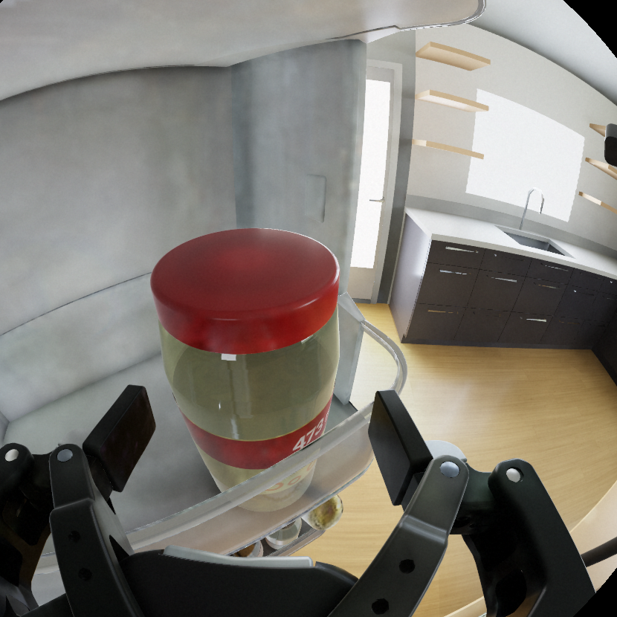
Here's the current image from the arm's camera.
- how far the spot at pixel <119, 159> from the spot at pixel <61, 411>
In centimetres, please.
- 22.8 cm
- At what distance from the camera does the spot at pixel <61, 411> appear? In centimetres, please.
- 18.5 cm
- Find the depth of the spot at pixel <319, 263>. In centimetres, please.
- 9.0 cm
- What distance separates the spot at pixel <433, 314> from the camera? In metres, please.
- 1.894 m
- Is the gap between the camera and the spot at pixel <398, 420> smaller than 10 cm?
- yes
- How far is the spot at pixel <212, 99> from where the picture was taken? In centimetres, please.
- 18.6 cm
